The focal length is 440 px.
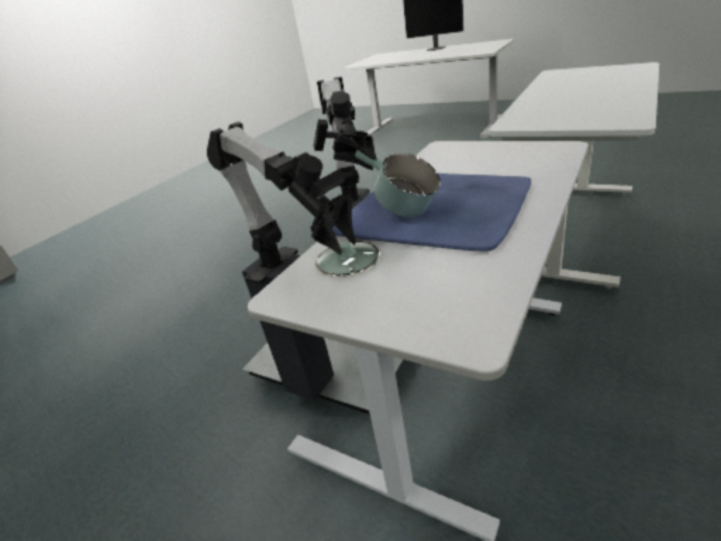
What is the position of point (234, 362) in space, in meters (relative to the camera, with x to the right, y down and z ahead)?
(-0.578, 0.423, 2.000)

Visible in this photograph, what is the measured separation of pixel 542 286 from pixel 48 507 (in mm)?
2185

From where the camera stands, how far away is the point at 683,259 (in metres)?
2.104

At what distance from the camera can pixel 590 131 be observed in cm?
165.3

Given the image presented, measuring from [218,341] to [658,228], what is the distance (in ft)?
7.854

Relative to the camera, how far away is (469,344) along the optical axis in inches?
31.46

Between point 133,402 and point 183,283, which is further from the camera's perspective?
point 183,283

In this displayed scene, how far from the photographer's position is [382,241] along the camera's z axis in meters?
1.179

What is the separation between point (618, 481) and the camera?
1.284 m

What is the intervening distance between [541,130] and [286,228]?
1886 millimetres

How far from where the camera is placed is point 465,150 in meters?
1.688

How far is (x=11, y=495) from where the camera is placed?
1.586 m

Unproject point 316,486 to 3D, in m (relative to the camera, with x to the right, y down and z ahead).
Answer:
(-0.145, 0.706, 1.423)

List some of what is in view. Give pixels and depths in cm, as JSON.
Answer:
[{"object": "glass pot lid", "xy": [324, 262], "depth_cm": 110.8}, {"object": "green pot", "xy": [411, 181], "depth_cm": 131.2}]

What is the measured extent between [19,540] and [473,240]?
1.737 metres

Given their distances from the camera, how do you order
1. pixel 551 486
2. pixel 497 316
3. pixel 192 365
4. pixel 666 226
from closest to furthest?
pixel 497 316 → pixel 551 486 → pixel 192 365 → pixel 666 226

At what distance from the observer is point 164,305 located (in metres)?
2.522

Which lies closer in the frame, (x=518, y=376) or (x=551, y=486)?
(x=551, y=486)
